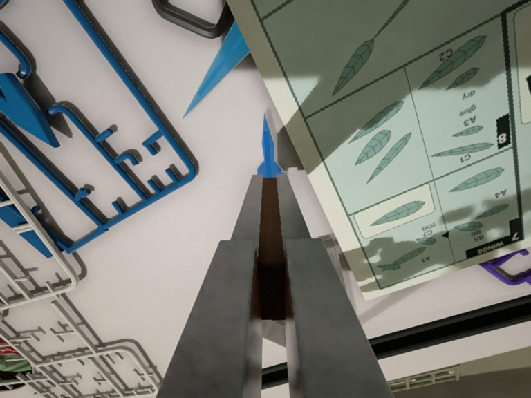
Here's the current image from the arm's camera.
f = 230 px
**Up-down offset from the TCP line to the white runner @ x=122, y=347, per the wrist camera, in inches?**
Down by 4.7 in

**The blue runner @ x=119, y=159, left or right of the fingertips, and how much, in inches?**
Left by 2.5 in

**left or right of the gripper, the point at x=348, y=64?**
Right

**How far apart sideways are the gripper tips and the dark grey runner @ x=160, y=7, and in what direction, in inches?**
Left by 1.4 in

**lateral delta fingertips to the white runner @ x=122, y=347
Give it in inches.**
Left by 3.8 in

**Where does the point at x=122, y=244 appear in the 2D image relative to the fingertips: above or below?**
Below

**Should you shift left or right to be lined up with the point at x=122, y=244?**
Left

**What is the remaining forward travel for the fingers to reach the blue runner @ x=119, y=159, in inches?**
Approx. 0.7 in

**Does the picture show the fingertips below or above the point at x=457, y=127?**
Below

